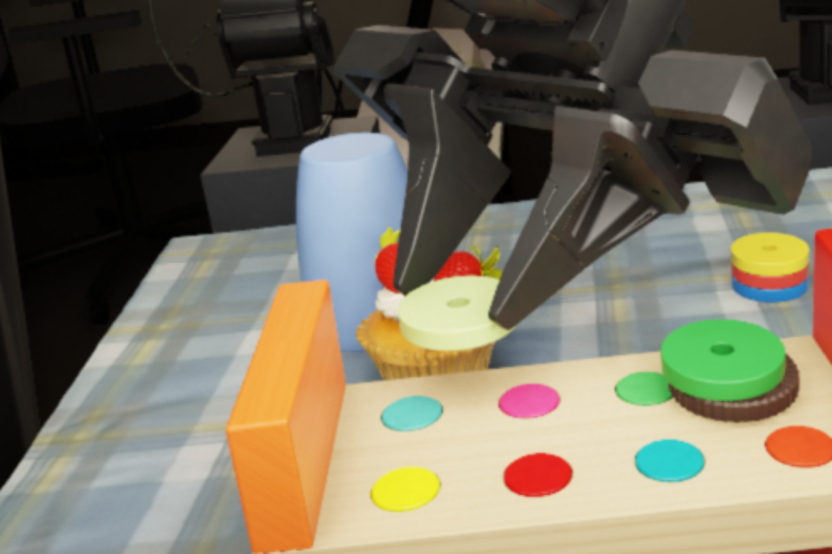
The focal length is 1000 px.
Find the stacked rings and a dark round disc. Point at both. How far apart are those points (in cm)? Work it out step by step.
Stacked rings: pixel (795, 256), depth ≈ 55.1 cm
Dark round disc: pixel (770, 398), depth ≈ 33.6 cm
Gap in the image plane ≈ 7.7 cm
Depth gap = 55.1 - 33.6 = 21.5 cm
Distance = sqrt(gap in the image plane^2 + depth gap^2) = sqrt(7.7^2 + 21.5^2) = 22.8 cm
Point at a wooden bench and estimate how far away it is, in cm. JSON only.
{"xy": [317, 463], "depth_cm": 31.7}
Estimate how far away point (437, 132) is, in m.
0.371
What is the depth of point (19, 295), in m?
1.570
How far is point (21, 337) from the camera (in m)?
1.542
